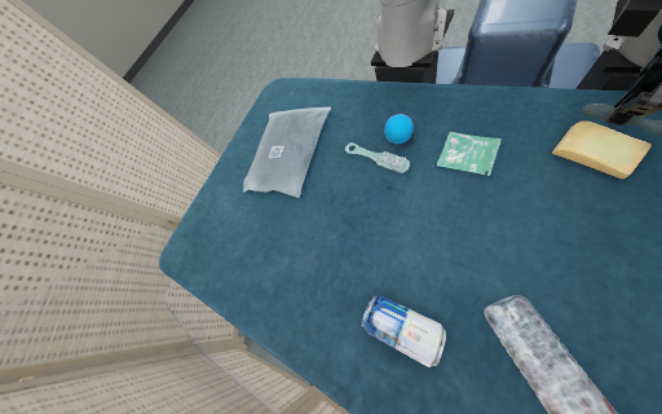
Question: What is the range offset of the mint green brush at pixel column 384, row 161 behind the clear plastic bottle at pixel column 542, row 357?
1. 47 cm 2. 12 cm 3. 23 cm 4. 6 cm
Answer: 3

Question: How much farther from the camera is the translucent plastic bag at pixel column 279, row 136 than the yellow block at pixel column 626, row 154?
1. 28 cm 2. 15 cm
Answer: 1

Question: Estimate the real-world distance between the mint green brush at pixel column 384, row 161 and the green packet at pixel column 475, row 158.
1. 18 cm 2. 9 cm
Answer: 1

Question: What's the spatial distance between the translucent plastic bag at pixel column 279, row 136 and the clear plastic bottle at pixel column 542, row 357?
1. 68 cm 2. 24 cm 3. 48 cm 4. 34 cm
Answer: 1

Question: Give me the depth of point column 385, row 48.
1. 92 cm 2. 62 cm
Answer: 2

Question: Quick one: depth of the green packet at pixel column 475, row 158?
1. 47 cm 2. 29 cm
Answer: 1

